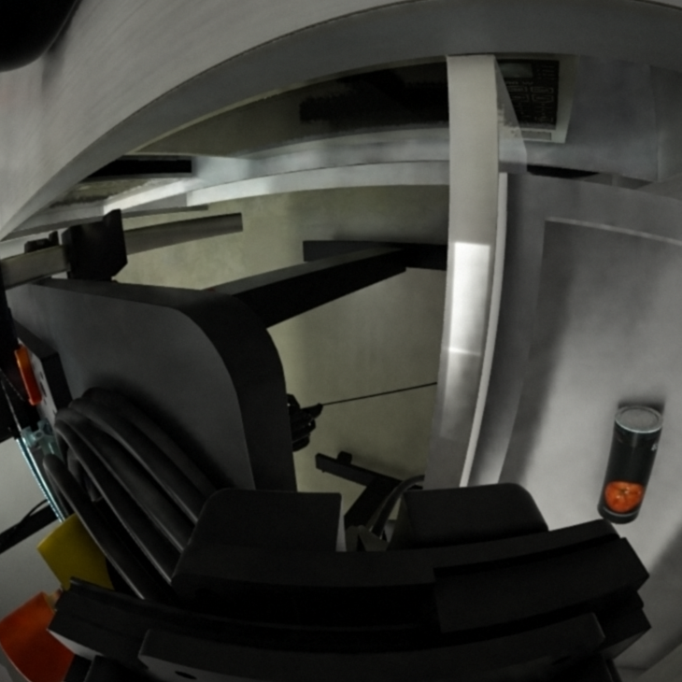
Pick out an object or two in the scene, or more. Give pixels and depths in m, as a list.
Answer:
- black cylindrical container (632,473): 0.190 m

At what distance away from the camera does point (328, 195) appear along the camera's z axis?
109.9cm

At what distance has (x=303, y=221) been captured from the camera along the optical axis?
117.9 cm

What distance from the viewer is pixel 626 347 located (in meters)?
0.21

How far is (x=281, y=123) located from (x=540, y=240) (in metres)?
0.34

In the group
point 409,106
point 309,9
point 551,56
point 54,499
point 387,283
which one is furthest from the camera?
point 387,283

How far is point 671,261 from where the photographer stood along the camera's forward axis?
0.17 m

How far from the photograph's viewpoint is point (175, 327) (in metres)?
0.08

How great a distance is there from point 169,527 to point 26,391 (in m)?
0.18

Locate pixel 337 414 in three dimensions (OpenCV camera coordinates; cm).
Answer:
(-1.3, 27.9, 135.8)

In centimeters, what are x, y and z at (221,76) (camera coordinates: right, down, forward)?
(-4.5, -10.0, 10.6)

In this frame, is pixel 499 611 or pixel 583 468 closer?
pixel 499 611

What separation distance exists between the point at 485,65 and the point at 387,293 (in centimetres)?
101.5

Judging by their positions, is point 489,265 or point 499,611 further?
point 489,265

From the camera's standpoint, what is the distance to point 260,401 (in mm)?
84

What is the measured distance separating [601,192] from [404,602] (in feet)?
0.48

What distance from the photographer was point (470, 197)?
0.361ft

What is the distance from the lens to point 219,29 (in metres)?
0.09
